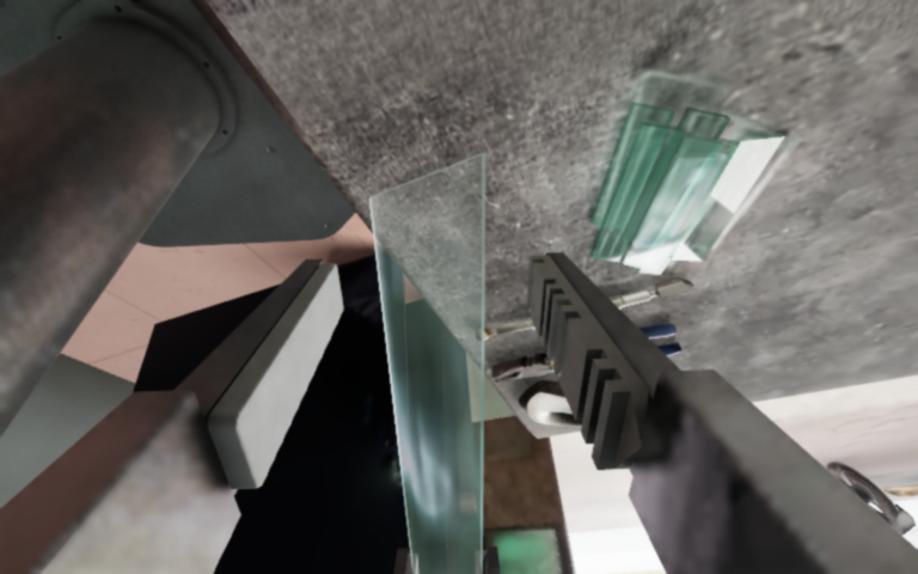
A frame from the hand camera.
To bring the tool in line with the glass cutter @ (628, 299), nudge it right.
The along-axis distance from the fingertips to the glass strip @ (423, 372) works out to 0.9 centimetres.
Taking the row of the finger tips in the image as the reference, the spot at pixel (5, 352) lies below it.
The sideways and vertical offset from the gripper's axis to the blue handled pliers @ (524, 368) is 8.4 centimetres right and 21.3 centimetres down.
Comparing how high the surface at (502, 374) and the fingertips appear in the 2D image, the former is lower.
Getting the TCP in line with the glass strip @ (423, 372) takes 0.4 centimetres left and 3.0 centimetres down.
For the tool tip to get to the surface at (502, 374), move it 6.3 centimetres right, 22.3 centimetres down and 25.3 centimetres forward.
